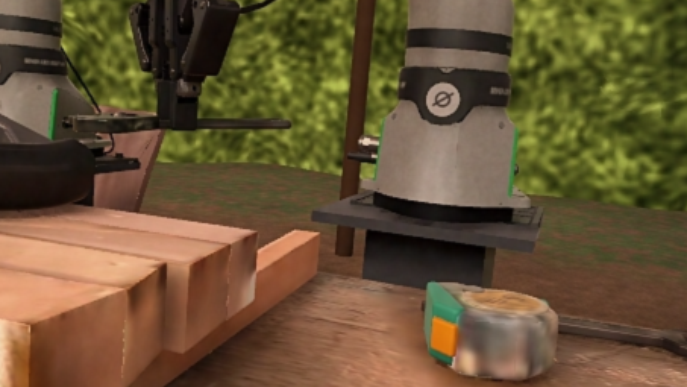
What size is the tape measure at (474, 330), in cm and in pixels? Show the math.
Real size ≈ 6.5 cm
Edge pixels: (424, 325), (556, 340)
Size in the image = √((556 − 424)² + (340 − 325)²) = 133 px
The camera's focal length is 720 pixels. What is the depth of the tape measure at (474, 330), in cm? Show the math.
Distance from the camera = focal length × real size / size in the image = 720 × 6.5 / 133 = 35.2 cm
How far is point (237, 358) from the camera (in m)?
0.351
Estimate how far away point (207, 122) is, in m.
0.571
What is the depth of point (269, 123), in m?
0.603
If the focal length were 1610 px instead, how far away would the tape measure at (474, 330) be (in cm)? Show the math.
Distance from the camera = focal length × real size / size in the image = 1610 × 6.5 / 133 = 78.7 cm
